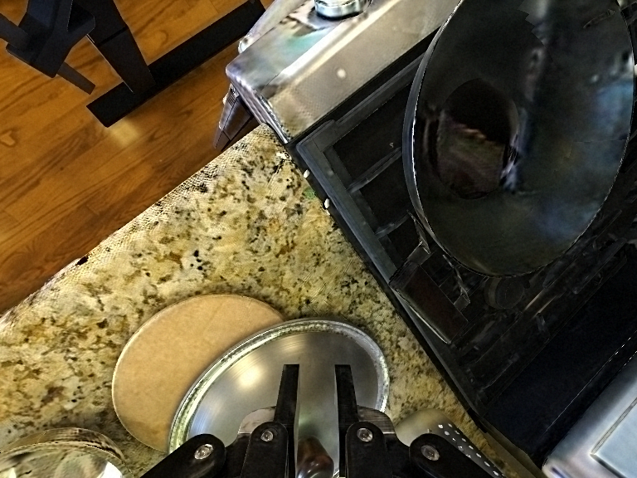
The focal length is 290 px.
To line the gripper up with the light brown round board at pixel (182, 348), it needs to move 129 mm to the left.
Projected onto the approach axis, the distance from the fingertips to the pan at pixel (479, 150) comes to 201 mm.
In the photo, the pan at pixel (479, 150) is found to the right of the gripper.
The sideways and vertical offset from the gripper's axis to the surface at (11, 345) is 251 mm to the left and 34 mm down.
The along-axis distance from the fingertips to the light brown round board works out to 134 mm.
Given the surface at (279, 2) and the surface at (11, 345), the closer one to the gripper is the surface at (11, 345).
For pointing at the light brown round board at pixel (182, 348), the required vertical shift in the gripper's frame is down.
